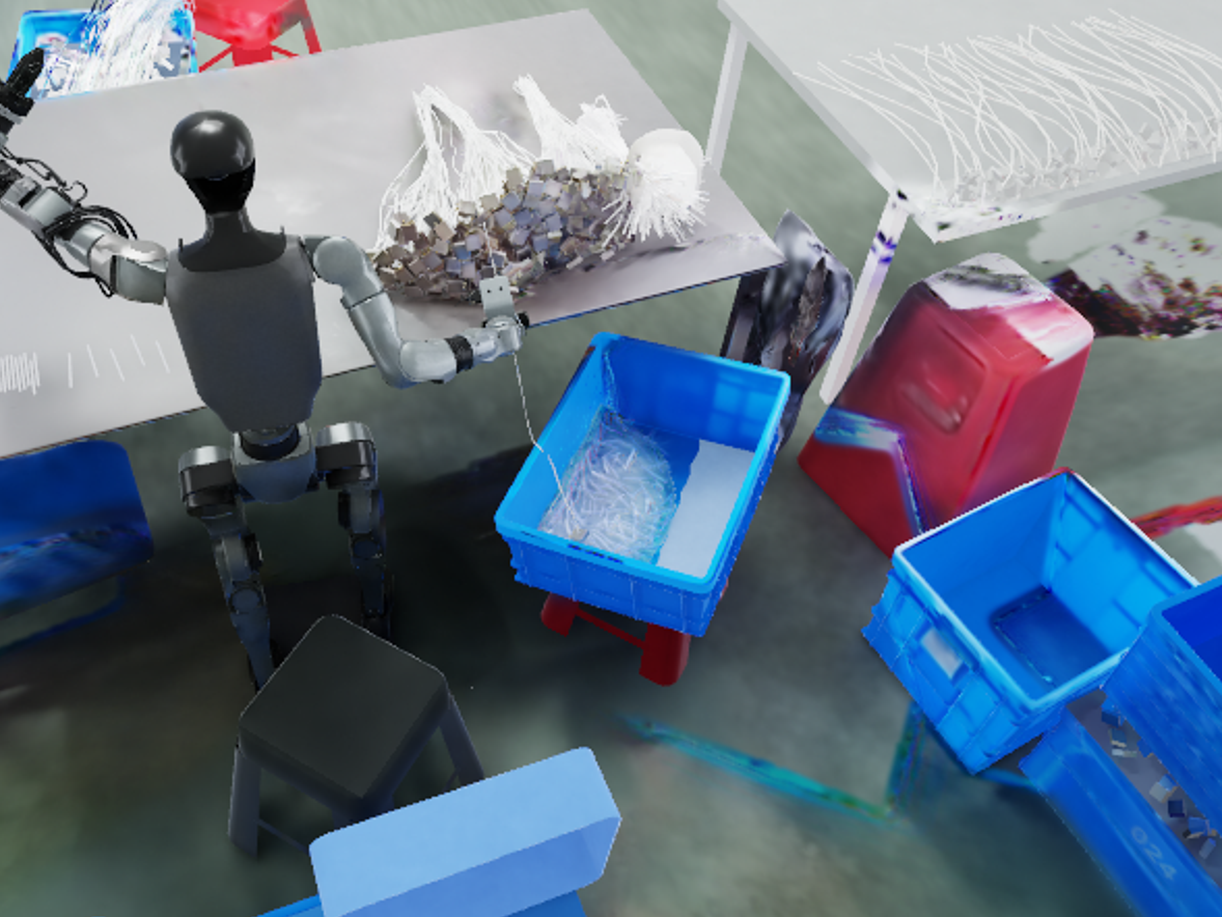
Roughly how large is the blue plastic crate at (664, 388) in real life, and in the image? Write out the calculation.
Physical size ≈ 55.4 cm
Opposite edges: (597, 605), (679, 348)
Size in pixels = sqrt((679 - 597)^2 + (605 - 348)^2) = 270 px
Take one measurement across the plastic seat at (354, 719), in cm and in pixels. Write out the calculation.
Physical size ≈ 39.6 cm
Opposite edges: (234, 772), (445, 680)
Size in pixels = sqrt((445 - 234)^2 + (772 - 680)^2) = 230 px
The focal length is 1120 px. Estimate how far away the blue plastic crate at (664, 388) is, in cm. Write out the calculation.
Distance = focal length * physical size / size in pixels = 1120 * 55.4 / 270 = 229.8 cm
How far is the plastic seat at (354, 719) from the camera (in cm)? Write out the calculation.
Distance = focal length * physical size / size in pixels = 1120 * 39.6 / 230 = 192.8 cm
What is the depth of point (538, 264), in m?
2.141
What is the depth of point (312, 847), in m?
1.527
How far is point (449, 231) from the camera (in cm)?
199.6
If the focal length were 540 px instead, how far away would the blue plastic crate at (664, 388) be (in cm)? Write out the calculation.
Distance = focal length * physical size / size in pixels = 540 * 55.4 / 270 = 110.8 cm
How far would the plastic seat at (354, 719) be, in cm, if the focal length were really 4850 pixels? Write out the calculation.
Distance = focal length * physical size / size in pixels = 4850 * 39.6 / 230 = 835.0 cm
